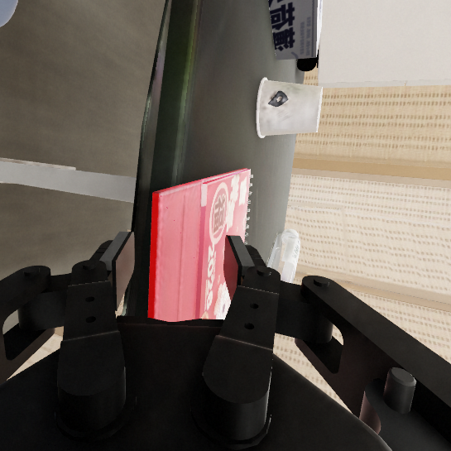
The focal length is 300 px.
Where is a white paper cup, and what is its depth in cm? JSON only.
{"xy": [276, 112], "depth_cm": 37.1}
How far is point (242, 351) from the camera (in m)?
0.060
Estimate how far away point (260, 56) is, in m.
0.365
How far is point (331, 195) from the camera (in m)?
1.153
